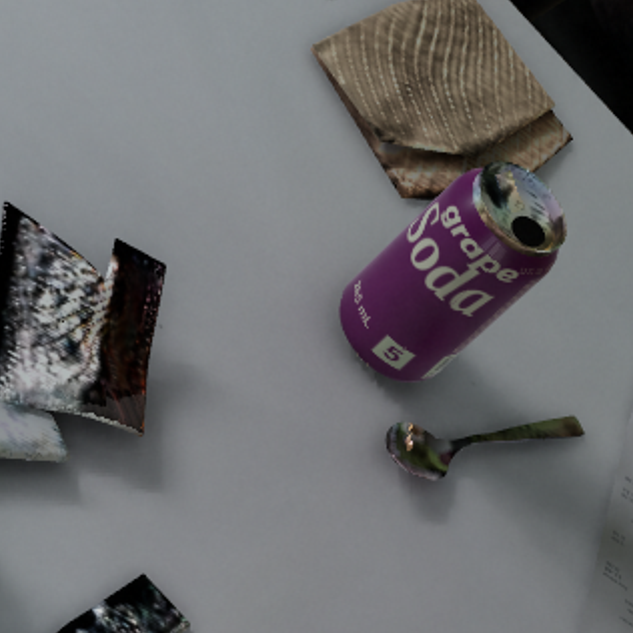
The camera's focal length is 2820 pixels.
The depth of the spot at pixel (469, 453) is 1.5 meters.
Relative to the camera, the small brown-white wrapper near (65, 351) sits at a depth of 1.3 meters.
The Euclidean distance from the purple soda can near (479, 213) to the small brown-white wrapper near (65, 351) measures 0.2 meters.
The camera depth at the spot at pixel (297, 127) is 1.5 meters.
The direct distance between the spot at pixel (609, 577) and the spot at pixel (583, 271) works out to 0.2 meters.
The depth of the spot at pixel (583, 271) exceeds that of the purple soda can near (479, 213) by 0.2 meters.
